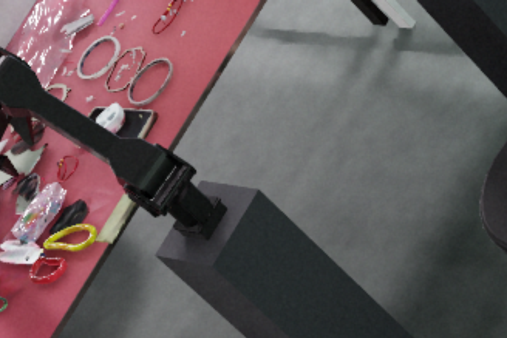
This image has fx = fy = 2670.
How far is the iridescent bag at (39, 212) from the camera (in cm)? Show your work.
Actual size ≈ 10.8 cm
Opposite edges: (19, 239), (60, 186)
Size in pixels = √((60 − 19)² + (239 − 186)²) = 67 px
Distance = focal length × actual size ÷ size in pixels = 2670 × 10.8 ÷ 67 = 430.4 cm
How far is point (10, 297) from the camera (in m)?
4.25
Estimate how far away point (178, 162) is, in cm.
396.8
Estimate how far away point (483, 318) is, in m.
4.62
